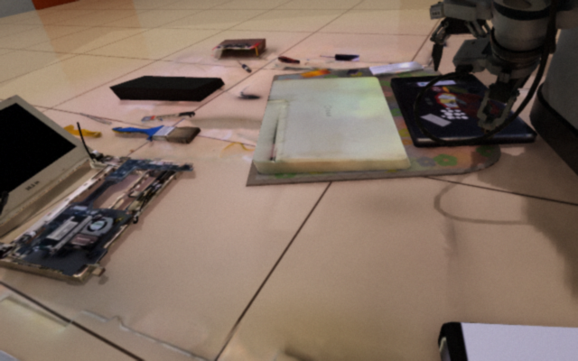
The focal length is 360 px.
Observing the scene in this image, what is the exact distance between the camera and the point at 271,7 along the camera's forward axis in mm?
1853

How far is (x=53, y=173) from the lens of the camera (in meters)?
0.62

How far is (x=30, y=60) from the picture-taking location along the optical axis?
4.586ft

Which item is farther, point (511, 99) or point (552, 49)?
point (511, 99)

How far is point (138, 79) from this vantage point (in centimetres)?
96.9

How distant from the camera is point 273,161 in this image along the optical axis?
0.59 m

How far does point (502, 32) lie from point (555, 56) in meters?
0.18

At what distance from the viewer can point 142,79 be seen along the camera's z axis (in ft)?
3.17

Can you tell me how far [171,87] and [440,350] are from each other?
2.573 ft

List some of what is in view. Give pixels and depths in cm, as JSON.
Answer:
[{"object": "large whitish flat box", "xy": [313, 113], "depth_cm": 72.0}, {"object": "black box", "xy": [181, 87], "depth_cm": 87.0}, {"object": "blue handled brush", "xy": [178, 135], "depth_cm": 73.2}, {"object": "blue motherboard", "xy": [76, 243], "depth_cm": 48.3}]

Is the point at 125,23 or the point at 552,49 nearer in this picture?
the point at 552,49

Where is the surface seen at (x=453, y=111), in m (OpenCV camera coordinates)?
(0.313, -0.131, 0.689)

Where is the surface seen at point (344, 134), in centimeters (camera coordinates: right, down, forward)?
(9.9, -8.3, 64.5)

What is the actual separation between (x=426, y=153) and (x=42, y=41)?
1826mm

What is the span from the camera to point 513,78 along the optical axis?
48.3 centimetres

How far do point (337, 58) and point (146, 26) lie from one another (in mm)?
1142

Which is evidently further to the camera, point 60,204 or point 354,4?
point 354,4

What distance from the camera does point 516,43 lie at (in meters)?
0.42
